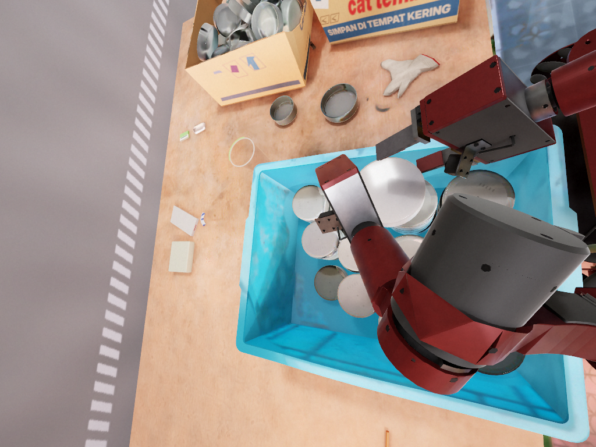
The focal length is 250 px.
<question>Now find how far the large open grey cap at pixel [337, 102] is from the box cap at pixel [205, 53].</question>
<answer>approximately 50.0 centimeters</answer>
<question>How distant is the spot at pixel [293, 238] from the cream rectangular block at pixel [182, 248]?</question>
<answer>approximately 48.3 centimeters</answer>
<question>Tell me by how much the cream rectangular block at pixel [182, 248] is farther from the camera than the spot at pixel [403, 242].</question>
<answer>approximately 45.8 centimeters</answer>
